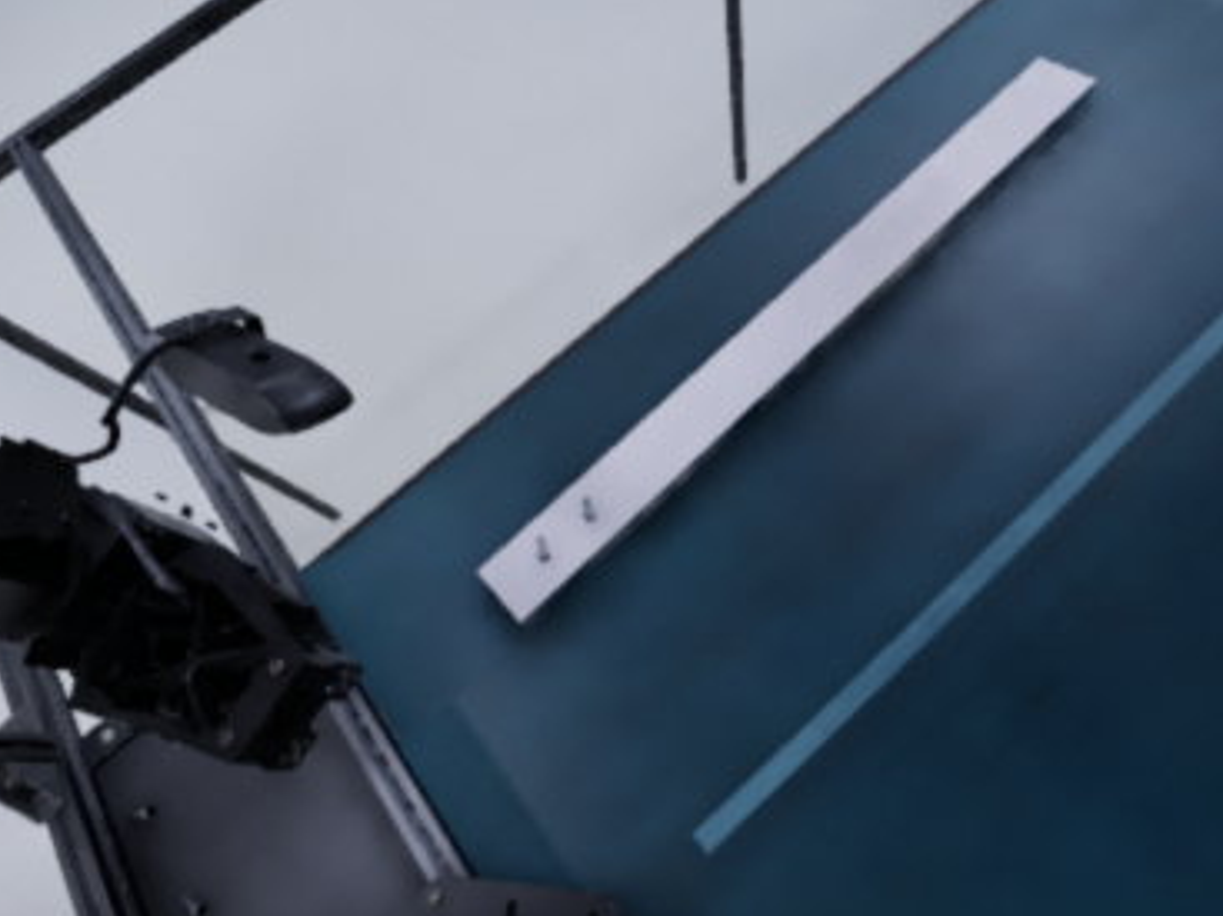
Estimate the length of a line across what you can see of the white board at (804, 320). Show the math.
Physical span ≈ 53.6 cm
Edges: (503, 599), (1076, 70)
Span in pixels = sqrt((1076 - 503)^2 + (599 - 70)^2) = 780 px
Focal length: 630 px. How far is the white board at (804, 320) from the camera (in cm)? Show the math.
Distance from the camera = focal length * physical span / span in pixels = 630 * 53.6 / 780 = 43.3 cm
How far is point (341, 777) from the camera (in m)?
0.369
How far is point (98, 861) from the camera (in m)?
0.357
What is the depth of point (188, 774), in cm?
38.7
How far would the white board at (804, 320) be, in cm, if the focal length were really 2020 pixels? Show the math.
Distance from the camera = focal length * physical span / span in pixels = 2020 * 53.6 / 780 = 138.8 cm
